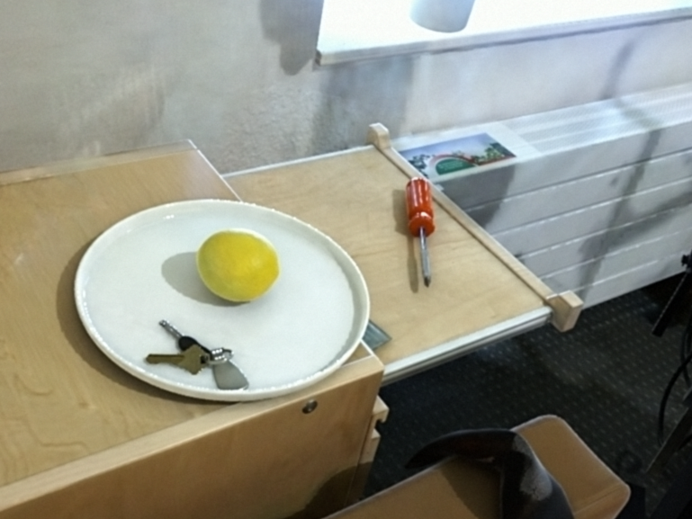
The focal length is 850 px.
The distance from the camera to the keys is 70.2 centimeters.
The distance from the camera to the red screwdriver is 100.6 centimeters.
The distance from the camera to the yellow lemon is 74.5 centimeters.
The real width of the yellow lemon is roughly 7.1 centimeters.
